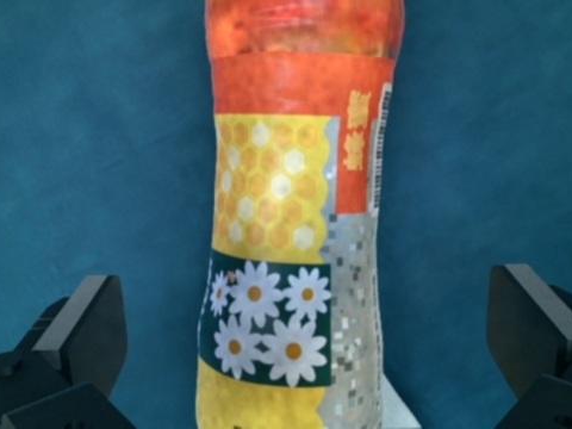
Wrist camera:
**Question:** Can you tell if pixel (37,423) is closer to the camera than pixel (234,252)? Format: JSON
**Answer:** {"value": true}

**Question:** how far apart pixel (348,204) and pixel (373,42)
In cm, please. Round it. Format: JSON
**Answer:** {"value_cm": 5}

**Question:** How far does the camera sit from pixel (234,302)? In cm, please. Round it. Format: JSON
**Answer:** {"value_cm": 21}

